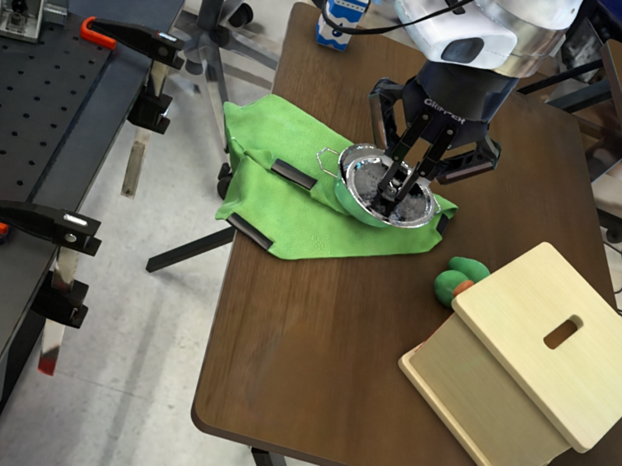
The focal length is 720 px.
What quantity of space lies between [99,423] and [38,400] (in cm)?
11.1

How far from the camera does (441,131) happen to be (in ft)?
2.09

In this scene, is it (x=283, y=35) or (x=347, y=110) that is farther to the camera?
(x=283, y=35)

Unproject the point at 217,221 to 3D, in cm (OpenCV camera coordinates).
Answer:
(-21.2, -2.7, 162.7)

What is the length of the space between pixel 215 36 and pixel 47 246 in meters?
1.25

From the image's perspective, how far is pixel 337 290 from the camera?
26.94 inches

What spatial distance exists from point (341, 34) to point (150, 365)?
2.457 ft

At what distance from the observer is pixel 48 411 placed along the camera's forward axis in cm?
123.0

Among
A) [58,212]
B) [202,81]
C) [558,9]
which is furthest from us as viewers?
[202,81]

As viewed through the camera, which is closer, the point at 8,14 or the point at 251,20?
the point at 8,14

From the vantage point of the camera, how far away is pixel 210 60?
5.576ft

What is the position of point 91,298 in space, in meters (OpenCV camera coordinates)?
(-0.428, 0.128, 1.393)

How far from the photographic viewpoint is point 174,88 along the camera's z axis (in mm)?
1848

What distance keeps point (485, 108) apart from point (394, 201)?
0.15 meters

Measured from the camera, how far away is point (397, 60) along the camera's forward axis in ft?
3.19

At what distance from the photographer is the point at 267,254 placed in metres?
0.68

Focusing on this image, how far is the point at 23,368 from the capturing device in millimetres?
1229
